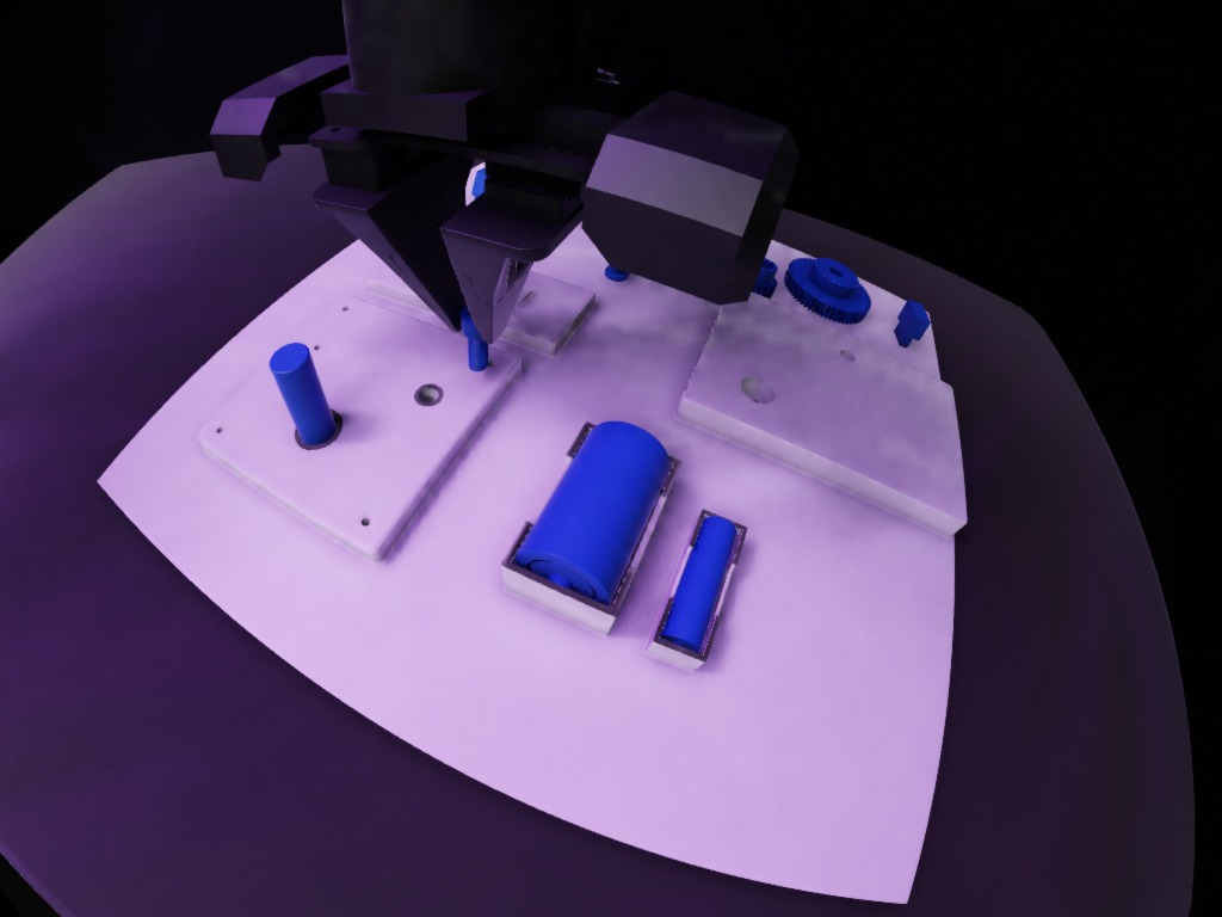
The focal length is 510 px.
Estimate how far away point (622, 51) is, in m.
0.142
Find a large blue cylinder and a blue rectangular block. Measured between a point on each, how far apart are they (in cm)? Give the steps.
Large blue cylinder: at (610, 479), depth ~ 16.4 cm
Blue rectangular block: at (915, 314), depth ~ 28.0 cm
Gap in the image plane ~ 21.8 cm
Depth gap = 28.0 - 16.4 = 11.6 cm
Straight-line distance = sqrt(gap in the image plane**2 + depth gap**2) = sqrt(21.8**2 + 11.6**2) = 24.7 cm
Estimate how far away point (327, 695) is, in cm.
14.2
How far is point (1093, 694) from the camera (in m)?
0.170
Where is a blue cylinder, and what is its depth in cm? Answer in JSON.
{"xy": [309, 393], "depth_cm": 16.4}
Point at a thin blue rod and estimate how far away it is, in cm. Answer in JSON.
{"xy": [693, 584], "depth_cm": 16.6}
